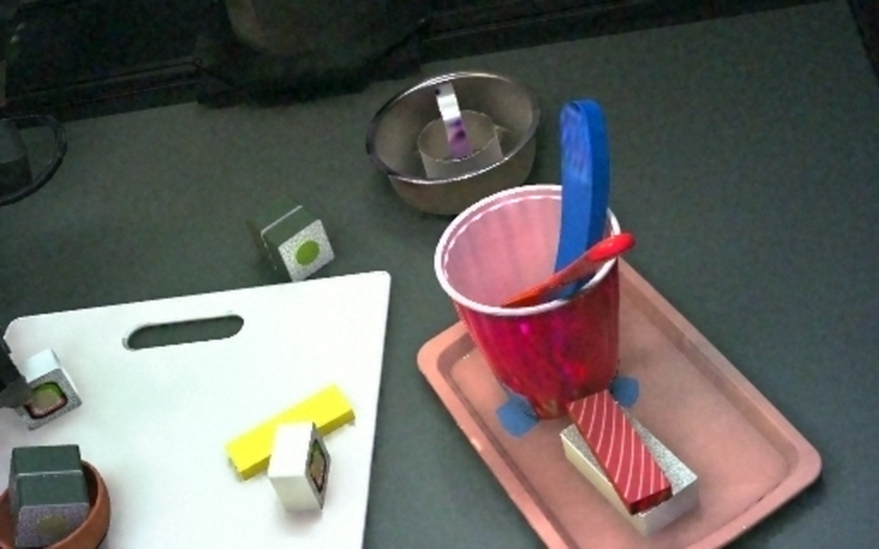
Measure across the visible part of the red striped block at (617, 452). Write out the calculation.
Real size: about 2.5 cm
Edge pixels: (599, 464), (640, 439)
Size in the image = sqrt((640 - 599)^2 + (464 - 439)^2) = 48 px
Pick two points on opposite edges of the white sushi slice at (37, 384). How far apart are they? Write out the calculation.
Real size: about 4.2 cm
Edge pixels: (24, 360), (55, 418)
Size in the image = sqrt((55 - 24)^2 + (418 - 360)^2) = 66 px
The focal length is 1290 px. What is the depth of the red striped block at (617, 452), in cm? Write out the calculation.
Depth = focal length * real size / size in the image = 1290 * 2.5 / 48 = 67.2 cm
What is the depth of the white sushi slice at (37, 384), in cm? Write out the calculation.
Depth = focal length * real size / size in the image = 1290 * 4.2 / 66 = 82.1 cm
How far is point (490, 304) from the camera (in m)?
0.743
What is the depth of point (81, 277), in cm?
93.1
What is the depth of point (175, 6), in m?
1.188
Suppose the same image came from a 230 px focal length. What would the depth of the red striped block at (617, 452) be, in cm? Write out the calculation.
Depth = focal length * real size / size in the image = 230 * 2.5 / 48 = 12.0 cm
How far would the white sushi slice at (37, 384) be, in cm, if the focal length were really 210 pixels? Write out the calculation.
Depth = focal length * real size / size in the image = 210 * 4.2 / 66 = 13.4 cm
